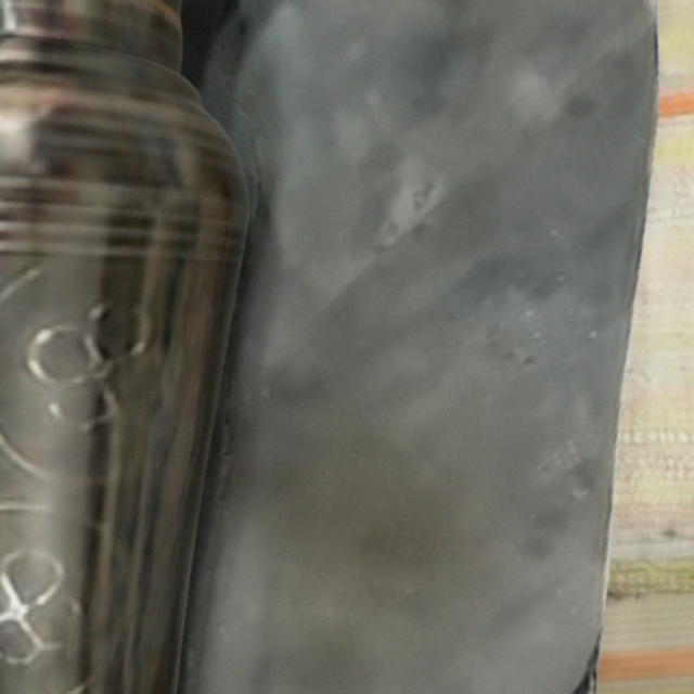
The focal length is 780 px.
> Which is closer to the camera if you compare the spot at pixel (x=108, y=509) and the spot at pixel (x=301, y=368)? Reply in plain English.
Looks like the spot at pixel (x=108, y=509).
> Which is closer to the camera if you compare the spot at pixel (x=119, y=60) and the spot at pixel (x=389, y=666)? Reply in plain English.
Looks like the spot at pixel (x=119, y=60).
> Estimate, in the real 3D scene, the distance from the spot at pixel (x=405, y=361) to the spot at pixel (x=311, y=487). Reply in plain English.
About 0.047 metres apart.
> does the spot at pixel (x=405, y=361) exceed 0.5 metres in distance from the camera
No.
